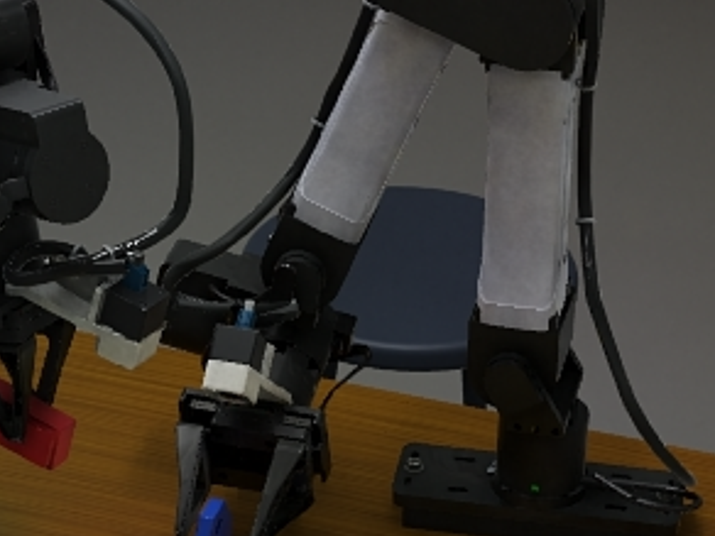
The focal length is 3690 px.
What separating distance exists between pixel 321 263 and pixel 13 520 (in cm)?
28.8

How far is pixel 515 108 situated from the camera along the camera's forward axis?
2.404 m

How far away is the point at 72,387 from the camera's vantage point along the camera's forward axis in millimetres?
2712

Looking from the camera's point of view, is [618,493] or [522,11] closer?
[522,11]

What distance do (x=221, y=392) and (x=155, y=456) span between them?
8.69 inches

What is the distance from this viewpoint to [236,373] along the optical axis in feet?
7.890

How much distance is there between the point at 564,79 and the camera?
238.5cm

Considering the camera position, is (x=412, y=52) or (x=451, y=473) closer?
(x=412, y=52)

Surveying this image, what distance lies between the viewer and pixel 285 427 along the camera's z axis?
2462 mm

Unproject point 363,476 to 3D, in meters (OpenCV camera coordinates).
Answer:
(0.004, 0.148, 2.620)

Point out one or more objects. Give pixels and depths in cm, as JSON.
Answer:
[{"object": "long red block", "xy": [52, 424], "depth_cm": 226.6}]

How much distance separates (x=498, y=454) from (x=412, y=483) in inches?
2.53

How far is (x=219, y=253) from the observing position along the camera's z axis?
247.2 centimetres

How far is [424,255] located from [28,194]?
137.6 cm

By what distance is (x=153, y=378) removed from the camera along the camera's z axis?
2.728 m

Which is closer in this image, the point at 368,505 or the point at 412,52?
the point at 412,52

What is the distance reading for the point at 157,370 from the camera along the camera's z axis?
8.983ft

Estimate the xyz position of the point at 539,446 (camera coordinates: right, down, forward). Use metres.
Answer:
(0.124, 0.122, 2.516)
